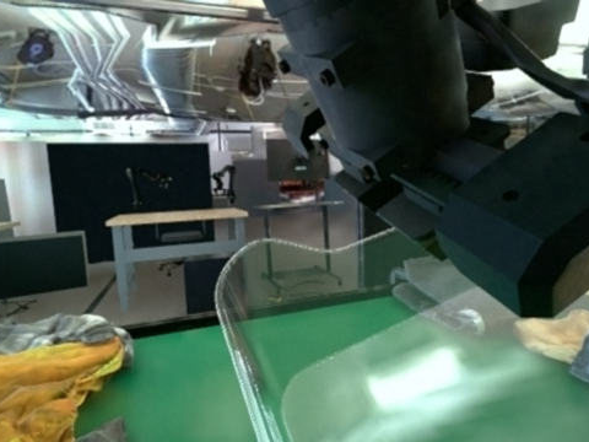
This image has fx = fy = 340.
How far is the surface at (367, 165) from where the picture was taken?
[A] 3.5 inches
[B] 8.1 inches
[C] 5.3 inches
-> C
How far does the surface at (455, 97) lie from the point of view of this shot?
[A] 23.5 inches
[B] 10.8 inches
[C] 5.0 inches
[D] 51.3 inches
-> C
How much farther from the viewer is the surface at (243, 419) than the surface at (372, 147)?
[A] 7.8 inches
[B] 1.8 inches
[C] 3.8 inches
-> A
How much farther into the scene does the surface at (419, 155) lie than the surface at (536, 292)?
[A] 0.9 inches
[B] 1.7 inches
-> B
